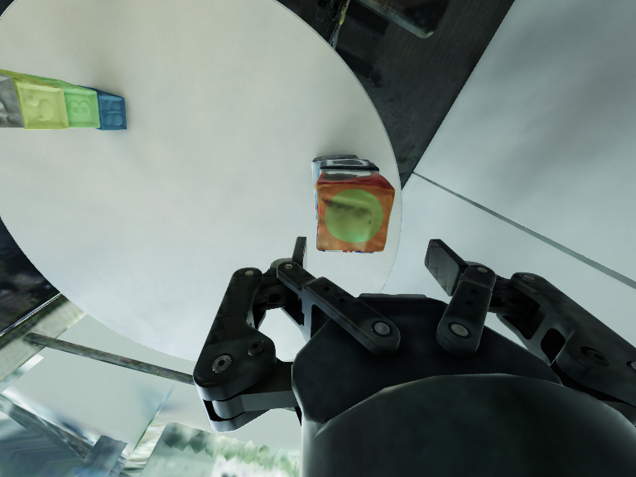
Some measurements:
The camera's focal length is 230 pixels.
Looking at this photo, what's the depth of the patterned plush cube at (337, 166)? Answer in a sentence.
Seen from the camera, the patterned plush cube at (337, 166) lies at a depth of 30.0 cm.
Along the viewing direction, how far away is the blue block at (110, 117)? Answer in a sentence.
The estimated depth of the blue block at (110, 117) from the camera is 39.1 cm.
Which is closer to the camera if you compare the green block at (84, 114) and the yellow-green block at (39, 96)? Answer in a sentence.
Comparing the green block at (84, 114) and the yellow-green block at (39, 96), the smaller distance from the camera belongs to the yellow-green block.
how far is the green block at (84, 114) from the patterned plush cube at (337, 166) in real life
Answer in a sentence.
Measured point to point, the patterned plush cube at (337, 166) and the green block at (84, 114) are 40.2 cm apart.
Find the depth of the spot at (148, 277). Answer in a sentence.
From where the picture was taken, the spot at (148, 277) is about 58.2 cm away.
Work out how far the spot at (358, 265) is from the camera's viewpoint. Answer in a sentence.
In camera coordinates, the spot at (358, 265) has a depth of 55.0 cm.
